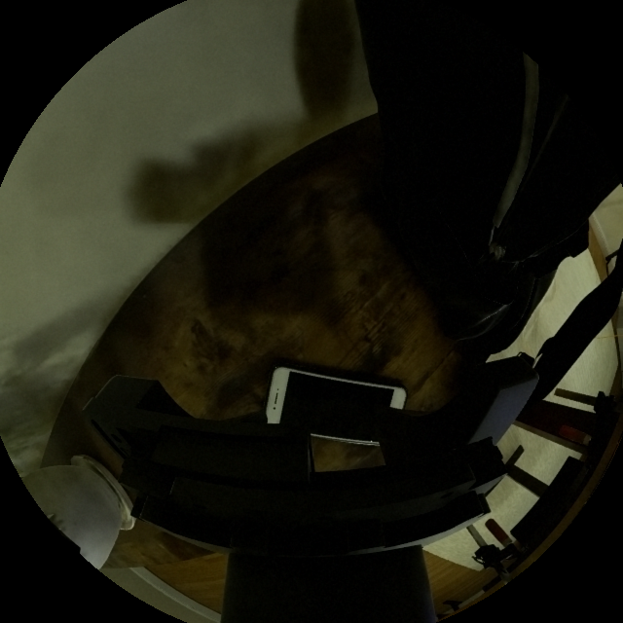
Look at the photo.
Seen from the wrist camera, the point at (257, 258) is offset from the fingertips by 6cm to the left.
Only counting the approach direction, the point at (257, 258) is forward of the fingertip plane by 13cm.
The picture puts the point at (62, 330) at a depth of 17cm.
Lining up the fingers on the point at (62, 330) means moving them 32cm to the left and 3cm up.
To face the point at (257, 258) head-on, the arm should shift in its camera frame up.
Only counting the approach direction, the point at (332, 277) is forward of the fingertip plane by 12cm.
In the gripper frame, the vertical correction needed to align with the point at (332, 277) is 6cm up.
